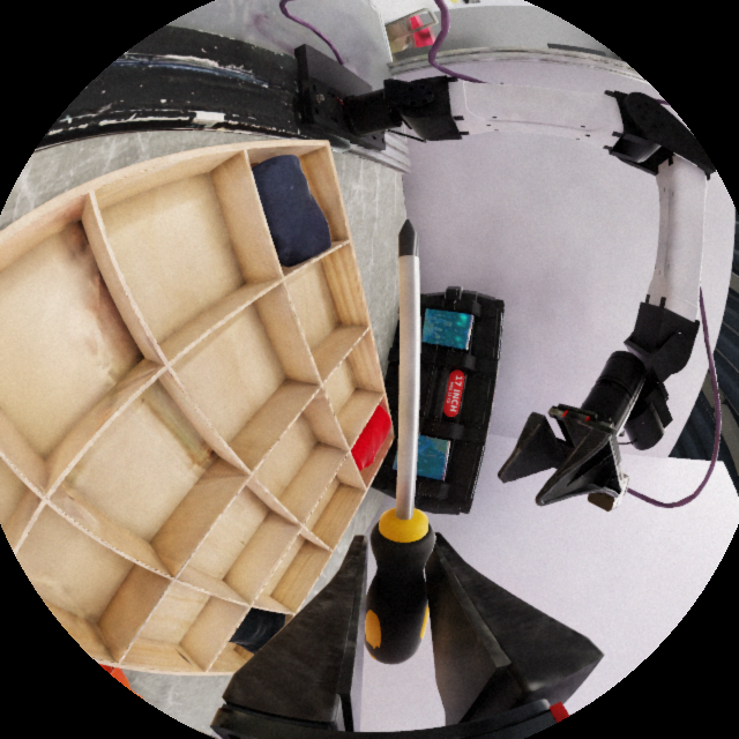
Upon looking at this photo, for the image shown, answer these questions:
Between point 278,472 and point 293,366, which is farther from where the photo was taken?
point 278,472

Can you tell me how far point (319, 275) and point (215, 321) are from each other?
0.174 metres

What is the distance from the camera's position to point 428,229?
587mm

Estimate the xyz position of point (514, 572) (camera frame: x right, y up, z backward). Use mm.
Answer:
(293, -410, -398)

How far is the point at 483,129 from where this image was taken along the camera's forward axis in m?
0.219

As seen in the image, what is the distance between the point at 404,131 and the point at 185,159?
58.6 cm

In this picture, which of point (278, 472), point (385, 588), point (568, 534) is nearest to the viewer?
point (385, 588)

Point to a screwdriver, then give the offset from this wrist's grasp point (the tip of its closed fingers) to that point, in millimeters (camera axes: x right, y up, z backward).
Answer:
(396,626), offset (-1, -20, 21)

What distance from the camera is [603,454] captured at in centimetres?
16.9

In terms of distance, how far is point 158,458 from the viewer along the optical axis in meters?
0.159

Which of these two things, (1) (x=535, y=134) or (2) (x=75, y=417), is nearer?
(2) (x=75, y=417)

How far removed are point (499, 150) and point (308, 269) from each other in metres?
0.521

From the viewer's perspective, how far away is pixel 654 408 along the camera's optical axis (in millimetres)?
194

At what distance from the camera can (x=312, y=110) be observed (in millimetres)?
204

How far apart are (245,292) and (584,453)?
0.300 metres

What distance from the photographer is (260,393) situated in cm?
25.3

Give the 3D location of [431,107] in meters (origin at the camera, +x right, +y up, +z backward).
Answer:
(0.068, 0.286, -0.200)

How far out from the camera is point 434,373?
0.467 meters
